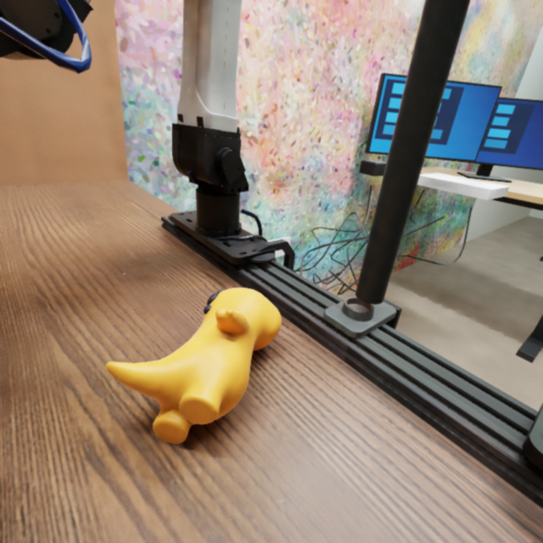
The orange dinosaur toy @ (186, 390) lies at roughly 18.3 centimeters from the camera.
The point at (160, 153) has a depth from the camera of 92.3 centimeters.
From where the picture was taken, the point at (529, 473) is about 18.8 centimeters away.
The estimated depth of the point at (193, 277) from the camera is 40.8 centimeters.
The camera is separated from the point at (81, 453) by 19.3 centimeters.
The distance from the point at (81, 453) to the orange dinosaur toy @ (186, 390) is 8.1 centimeters.
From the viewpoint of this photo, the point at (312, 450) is 20.8 centimeters away.
